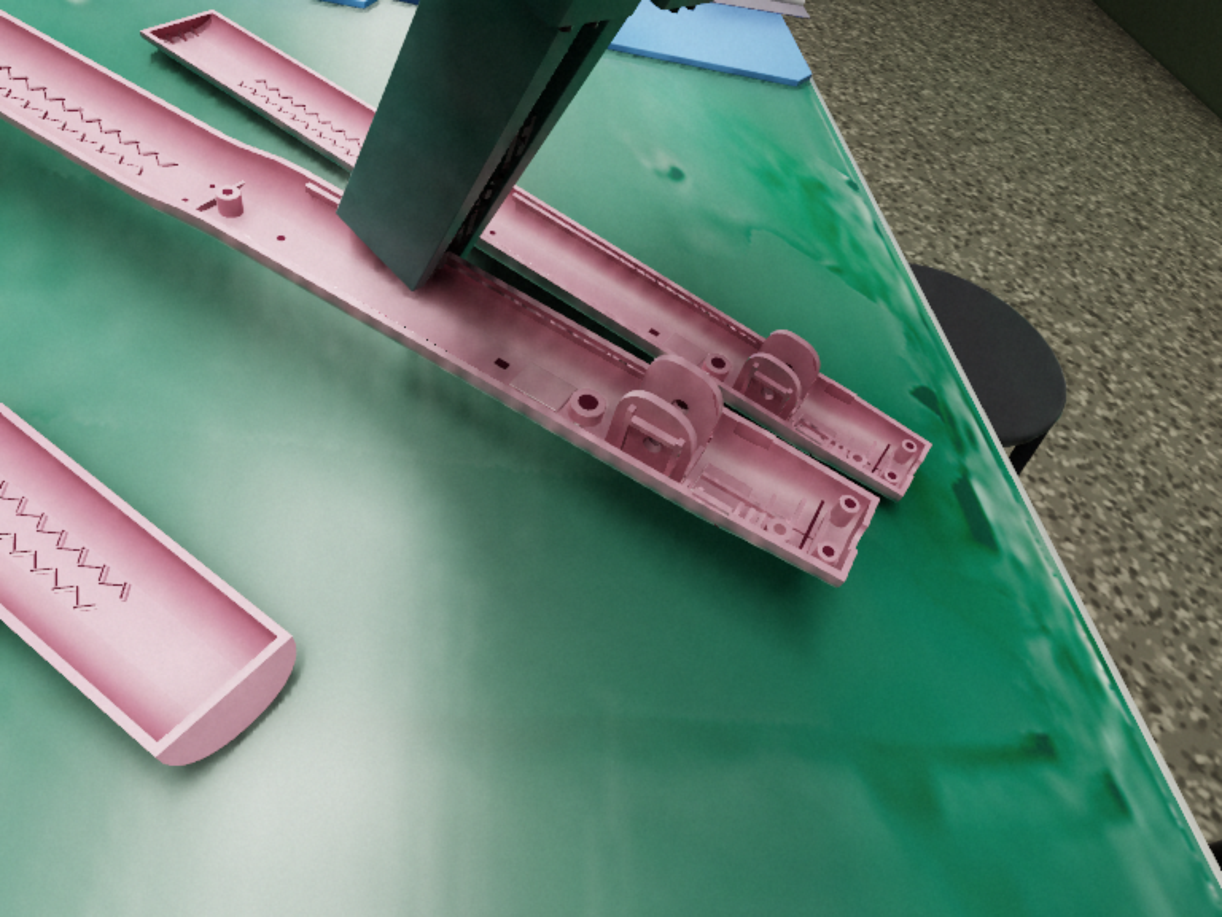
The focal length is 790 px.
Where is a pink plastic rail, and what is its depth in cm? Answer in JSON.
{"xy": [107, 588], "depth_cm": 15.4}
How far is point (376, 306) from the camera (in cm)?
17.5
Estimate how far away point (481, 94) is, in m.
0.141
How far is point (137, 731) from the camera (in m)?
0.133
